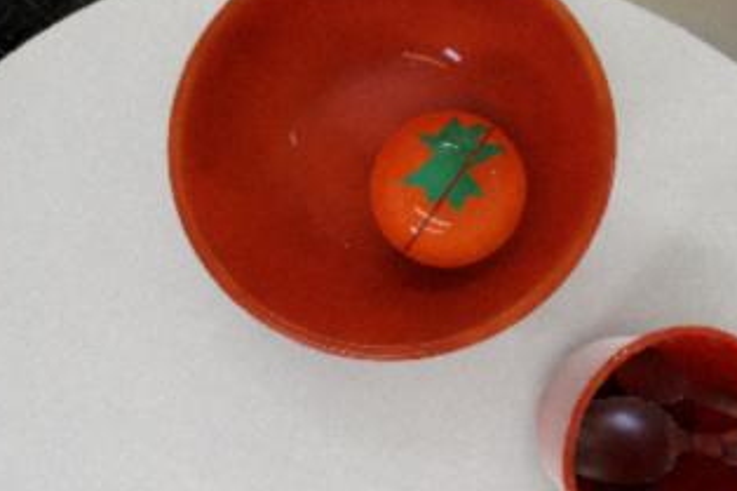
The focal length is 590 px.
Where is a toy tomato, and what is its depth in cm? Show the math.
Position in the image: (442, 163)
Edges: (448, 112), (448, 267)
Size in the image = 267 − 112 = 155 px
Physical size ≈ 5.7 cm
Depth = focal length × physical size / size in the image = 590 × 5.7 / 155 = 21.7 cm
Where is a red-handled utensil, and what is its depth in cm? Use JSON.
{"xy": [644, 431], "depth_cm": 23.9}
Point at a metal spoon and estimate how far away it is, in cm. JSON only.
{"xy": [670, 388], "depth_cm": 22.8}
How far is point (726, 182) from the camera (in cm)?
27.0
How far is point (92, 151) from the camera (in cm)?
25.7
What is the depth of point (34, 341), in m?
0.25
